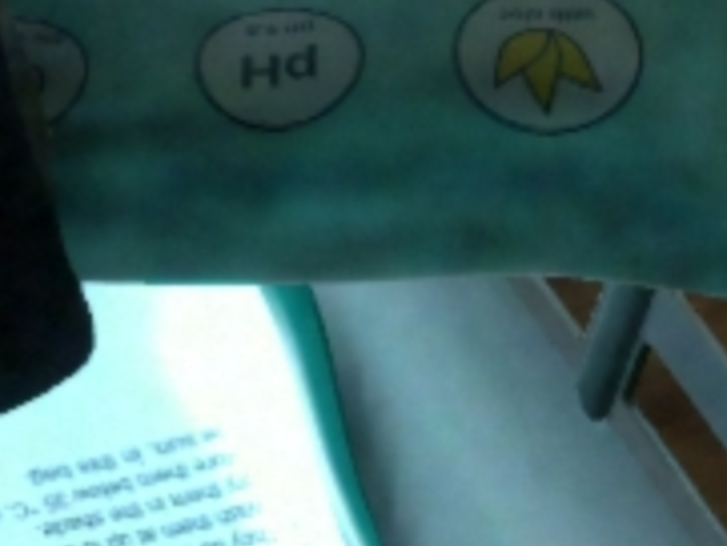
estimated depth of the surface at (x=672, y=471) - 21.6 inches
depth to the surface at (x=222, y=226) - 11.7 inches
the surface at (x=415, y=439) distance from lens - 22.5 inches
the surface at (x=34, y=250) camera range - 11.6 inches
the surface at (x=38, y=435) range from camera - 21.8 inches
